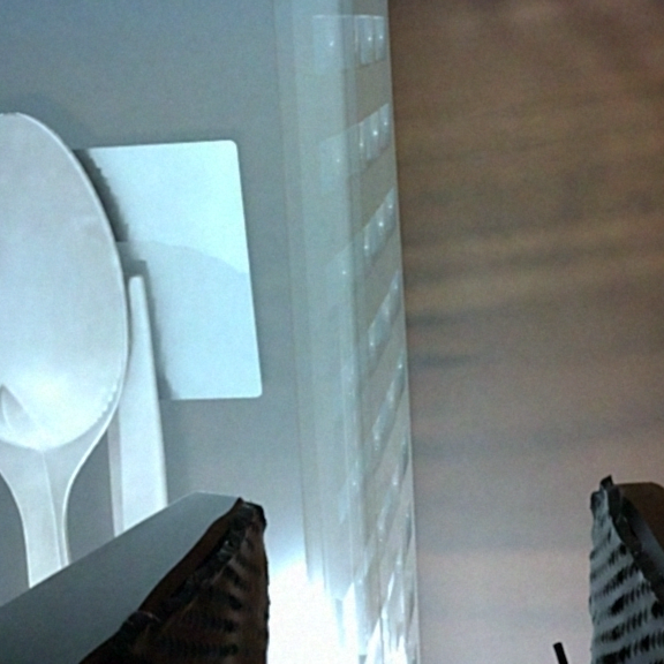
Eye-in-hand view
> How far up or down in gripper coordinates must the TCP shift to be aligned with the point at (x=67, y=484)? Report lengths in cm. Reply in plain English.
In the gripper's own frame, the vertical correction needed to align with the point at (x=67, y=484) is 7.1 centimeters down.
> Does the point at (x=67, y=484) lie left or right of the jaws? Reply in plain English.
In this image, the point at (x=67, y=484) sits on the gripper's left.
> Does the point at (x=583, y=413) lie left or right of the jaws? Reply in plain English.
In this image, the point at (x=583, y=413) sits on the gripper's right.
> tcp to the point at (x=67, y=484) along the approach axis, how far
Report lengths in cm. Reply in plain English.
The fingertips would come level with the point at (x=67, y=484) after a forward move of 11.5 centimeters.
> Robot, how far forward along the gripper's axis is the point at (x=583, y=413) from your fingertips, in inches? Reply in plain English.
The approach-axis offset between the TCP and the point at (x=583, y=413) is 4.7 inches.
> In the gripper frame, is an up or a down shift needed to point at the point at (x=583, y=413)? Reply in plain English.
To aim directly at the point at (x=583, y=413), the end effector must shift, in its own frame, down.
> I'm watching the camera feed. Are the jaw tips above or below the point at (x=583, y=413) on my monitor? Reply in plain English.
In the frame, the jaw tips are below the point at (x=583, y=413).
